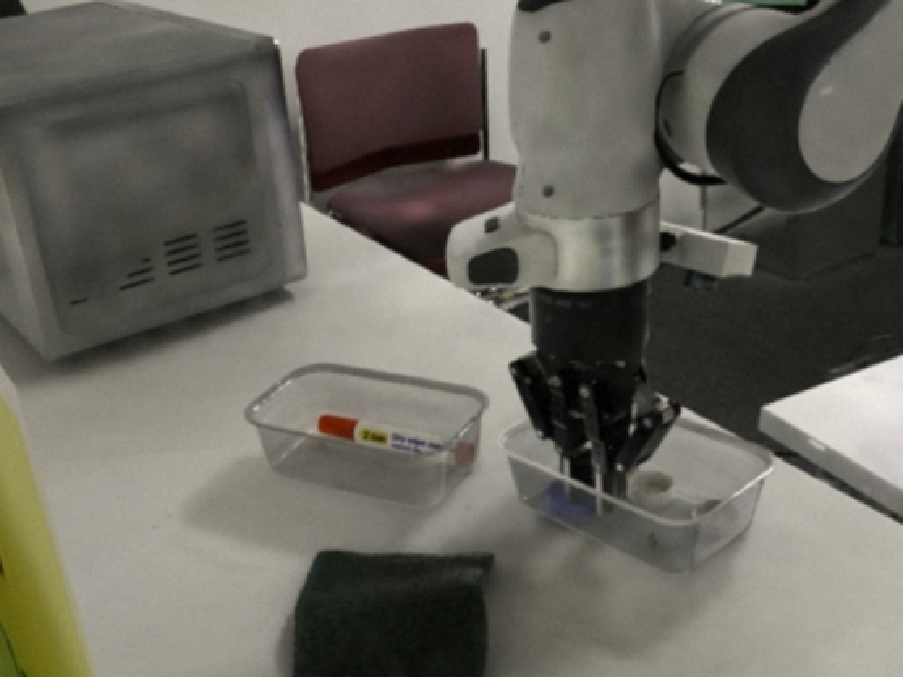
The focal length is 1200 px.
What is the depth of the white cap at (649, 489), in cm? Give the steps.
True span ≈ 3.1 cm
Opposite edges: (627, 489), (672, 489)
Span in the image = 672 - 627 = 45 px
Depth = focal length * true span / span in the image = 1200 * 3.1 / 45 = 82.7 cm
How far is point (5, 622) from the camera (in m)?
0.214
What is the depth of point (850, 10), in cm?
61.4
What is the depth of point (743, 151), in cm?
63.4
